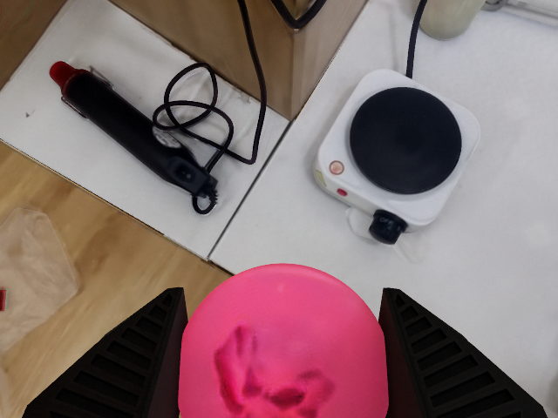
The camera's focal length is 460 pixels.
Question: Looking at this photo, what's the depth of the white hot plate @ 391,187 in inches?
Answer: 16.8 inches

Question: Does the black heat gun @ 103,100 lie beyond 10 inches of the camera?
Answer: yes

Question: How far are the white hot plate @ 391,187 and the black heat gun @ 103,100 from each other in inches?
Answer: 11.8 inches

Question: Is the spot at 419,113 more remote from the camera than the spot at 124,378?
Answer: yes

